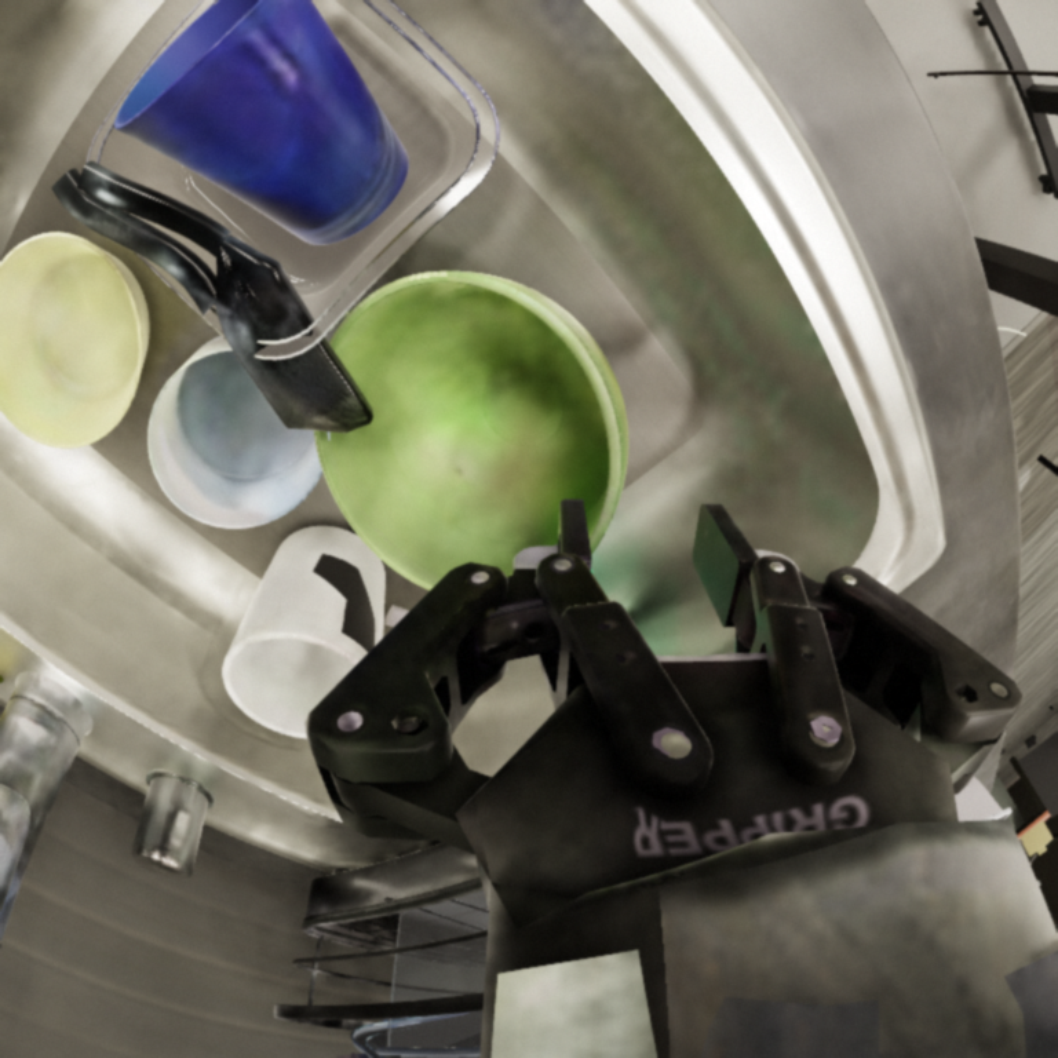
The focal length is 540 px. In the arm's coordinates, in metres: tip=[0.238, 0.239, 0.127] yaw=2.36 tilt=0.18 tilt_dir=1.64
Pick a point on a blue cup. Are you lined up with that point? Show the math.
Blue cup: pixel (305, 123)
Spot straight below the gripper: (615, 478)
Offset right in the picture ≈ -0.104 m
Offset up in the picture ≈ 0.128 m
Picture right, in the arm's axes = (cos(yaw), sin(yaw)) = (cos(2.36), sin(2.36)) = (-0.710, 0.704)
Picture up, in the arm's axes = (-sin(yaw), cos(yaw)) = (-0.704, -0.710)
Move = offset right × picture right + offset up × picture up = -0.104 × (-0.710, 0.704) + 0.128 × (-0.704, -0.710) = (-0.016, -0.164) m
Target = tip + move = (0.238, 0.239) + (-0.016, -0.164) = (0.222, 0.075) m
Length of the move = √((-0.016)² + (-0.164)²) = 0.165 m
Lined up (within 0.02 m)? 0.165 ≥ 0.02, so no
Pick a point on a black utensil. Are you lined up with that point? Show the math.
Black utensil: pixel (265, 294)
Spot straight below the gripper: (615, 478)
Offset right in the picture ≈ -0.130 m
Offset up in the picture ≈ 0.066 m
Picture right, in the arm's axes = (cos(yaw), sin(yaw)) = (cos(2.36), sin(2.36)) = (-0.710, 0.704)
Picture up, in the arm's axes = (-sin(yaw), cos(yaw)) = (-0.704, -0.710)
Move = offset right × picture right + offset up × picture up = -0.130 × (-0.710, 0.704) + 0.066 × (-0.704, -0.710) = (0.046, -0.138) m
Target = tip + move = (0.238, 0.239) + (0.046, -0.138) = (0.284, 0.101) m
Length of the move = √(0.046² + (-0.138)²) = 0.145 m
Lined up (within 0.02 m)? 0.145 ≥ 0.02, so no
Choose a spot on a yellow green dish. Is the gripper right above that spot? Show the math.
Yellow green dish: pixel (57, 374)
Spot straight below the gripper: (615, 478)
Offset right in the picture ≈ -0.308 m
Offset up in the picture ≈ 0.037 m
Picture right, in the arm's axes = (cos(yaw), sin(yaw)) = (cos(2.36), sin(2.36)) = (-0.710, 0.704)
Picture up, in the arm's axes = (-sin(yaw), cos(yaw)) = (-0.704, -0.710)
Move = offset right × picture right + offset up × picture up = -0.308 × (-0.710, 0.704) + 0.037 × (-0.704, -0.710) = (0.193, -0.243) m
Target = tip + move = (0.238, 0.239) + (0.193, -0.243) = (0.431, -0.004) m
Length of the move = √(0.193² + (-0.243)²) = 0.310 m
Lined up (within 0.02 m)? 0.310 ≥ 0.02, so no
